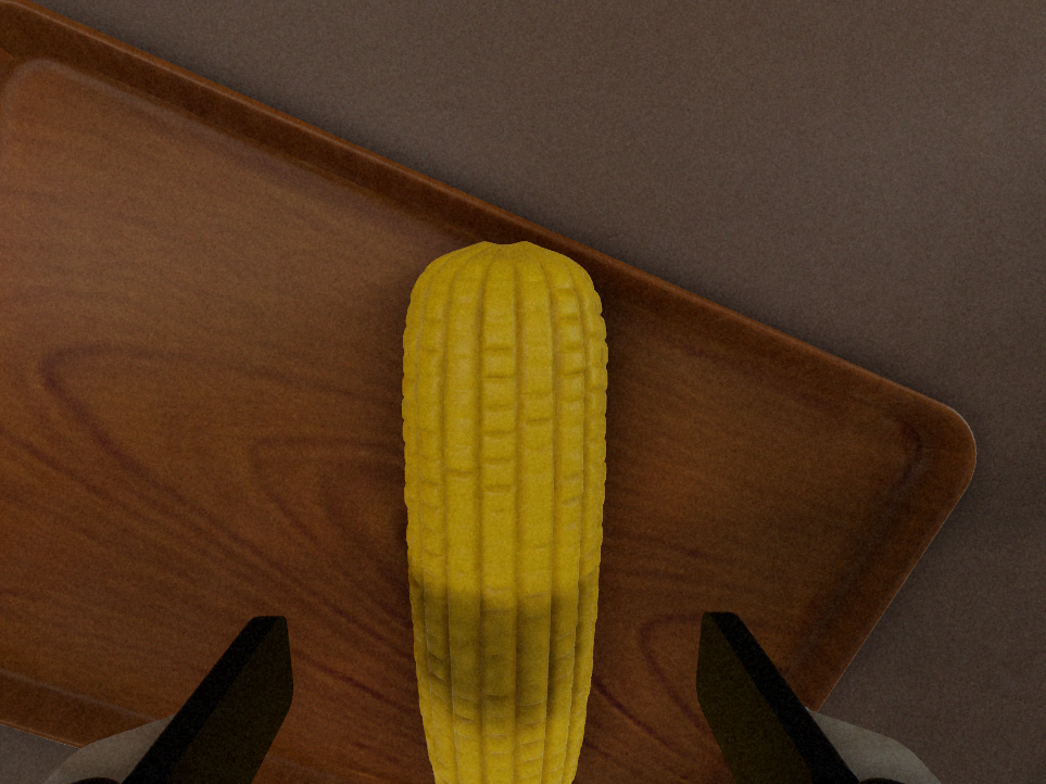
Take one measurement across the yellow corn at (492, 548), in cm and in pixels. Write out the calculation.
Actual size ≈ 4.8 cm
Edges: (408, 547), (600, 551)
Size in pixels = sqrt((600 - 408)^2 + (551 - 547)^2) = 192 px
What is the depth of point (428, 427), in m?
0.11
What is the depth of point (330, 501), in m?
0.16
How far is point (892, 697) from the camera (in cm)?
18.9
